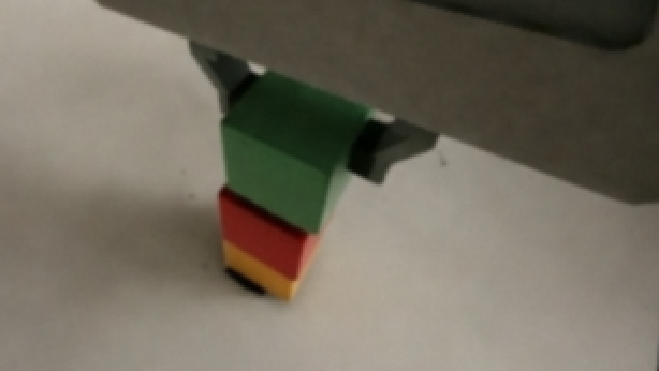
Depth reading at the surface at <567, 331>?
29.2 centimetres.
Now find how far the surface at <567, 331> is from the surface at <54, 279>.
31.1 centimetres.
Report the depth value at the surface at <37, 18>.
38.4 centimetres.
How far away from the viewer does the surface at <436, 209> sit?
32.5 centimetres.
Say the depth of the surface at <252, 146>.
15.0 centimetres.
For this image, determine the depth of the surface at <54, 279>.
24.1 centimetres.
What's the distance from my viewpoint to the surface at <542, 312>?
29.6 centimetres.
